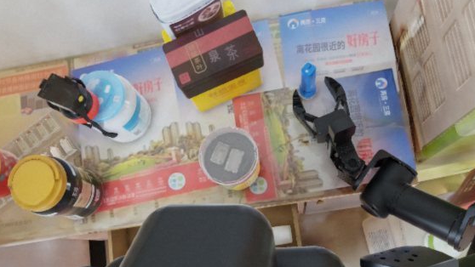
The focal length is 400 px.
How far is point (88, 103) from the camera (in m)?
0.87
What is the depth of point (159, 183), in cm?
103.6
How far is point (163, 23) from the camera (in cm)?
83.5
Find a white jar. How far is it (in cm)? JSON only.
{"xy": [132, 119], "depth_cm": 96.5}
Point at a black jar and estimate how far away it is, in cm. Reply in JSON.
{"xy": [75, 196], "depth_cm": 91.1}
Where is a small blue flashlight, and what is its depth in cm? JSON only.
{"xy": [310, 88], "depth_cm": 97.6}
